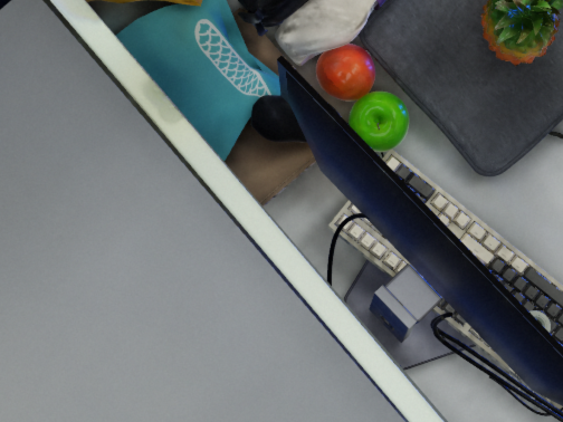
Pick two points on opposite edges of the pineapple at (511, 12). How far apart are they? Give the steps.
Real size ~ 10.3 cm
Edge pixels: (487, 3), (558, 31)
Size in the image = sqrt((558 - 487)**2 + (31 - 3)**2) = 76 px
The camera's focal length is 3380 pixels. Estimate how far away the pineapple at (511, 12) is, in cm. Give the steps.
Depth = focal length * real size / size in the image = 3380 * 10.3 / 76 = 458.1 cm
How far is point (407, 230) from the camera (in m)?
4.153
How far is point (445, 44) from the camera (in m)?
4.593
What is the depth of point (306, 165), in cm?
457.6
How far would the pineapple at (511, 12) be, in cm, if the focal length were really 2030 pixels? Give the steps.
Depth = focal length * real size / size in the image = 2030 * 10.3 / 76 = 275.1 cm
